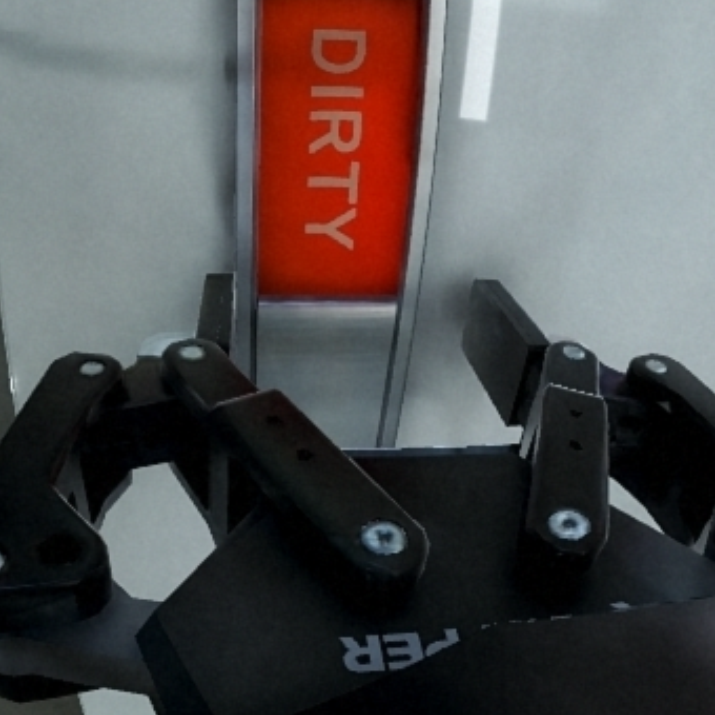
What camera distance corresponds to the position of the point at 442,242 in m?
0.173

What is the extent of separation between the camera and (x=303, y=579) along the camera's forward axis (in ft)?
0.260

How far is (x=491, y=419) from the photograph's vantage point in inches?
8.20

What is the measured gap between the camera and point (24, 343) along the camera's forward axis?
0.169m

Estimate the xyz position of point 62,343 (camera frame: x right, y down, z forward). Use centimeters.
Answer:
(-8.3, -0.3, 17.1)

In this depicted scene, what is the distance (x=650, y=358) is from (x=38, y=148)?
15.2 cm

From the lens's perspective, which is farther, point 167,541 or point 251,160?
point 167,541

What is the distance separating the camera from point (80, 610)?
73mm

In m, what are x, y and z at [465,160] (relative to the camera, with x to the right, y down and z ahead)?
(0.029, -0.050, 0.162)

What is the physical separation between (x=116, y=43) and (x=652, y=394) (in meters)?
0.142

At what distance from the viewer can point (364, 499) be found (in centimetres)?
8.4

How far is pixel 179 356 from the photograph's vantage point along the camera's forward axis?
4.56 inches

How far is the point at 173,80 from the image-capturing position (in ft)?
0.457

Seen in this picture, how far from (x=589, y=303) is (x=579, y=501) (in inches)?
4.59

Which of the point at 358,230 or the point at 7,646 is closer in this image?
the point at 7,646

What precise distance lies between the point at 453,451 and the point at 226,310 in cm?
6.2

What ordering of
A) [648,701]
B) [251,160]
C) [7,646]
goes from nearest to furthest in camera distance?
[648,701] < [7,646] < [251,160]

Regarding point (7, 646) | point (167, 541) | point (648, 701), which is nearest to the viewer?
point (648, 701)

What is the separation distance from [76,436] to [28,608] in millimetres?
32

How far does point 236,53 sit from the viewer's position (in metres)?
0.132

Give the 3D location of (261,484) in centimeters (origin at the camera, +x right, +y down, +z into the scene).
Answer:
(-1.3, 1.8, 9.1)

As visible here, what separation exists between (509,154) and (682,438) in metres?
0.083

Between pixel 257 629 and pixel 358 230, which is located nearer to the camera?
pixel 257 629
